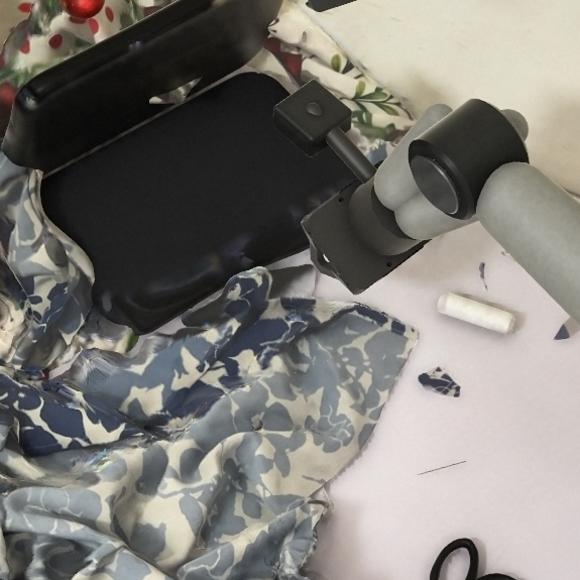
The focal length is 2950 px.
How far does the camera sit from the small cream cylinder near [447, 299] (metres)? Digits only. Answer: 2.19
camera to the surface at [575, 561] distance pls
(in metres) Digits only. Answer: 2.08
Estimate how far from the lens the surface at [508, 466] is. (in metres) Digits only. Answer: 2.13
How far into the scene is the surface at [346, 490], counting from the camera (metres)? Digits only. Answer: 2.11
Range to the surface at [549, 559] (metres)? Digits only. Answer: 2.08
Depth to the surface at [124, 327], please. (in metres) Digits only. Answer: 2.17
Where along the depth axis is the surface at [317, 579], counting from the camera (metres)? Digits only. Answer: 2.02
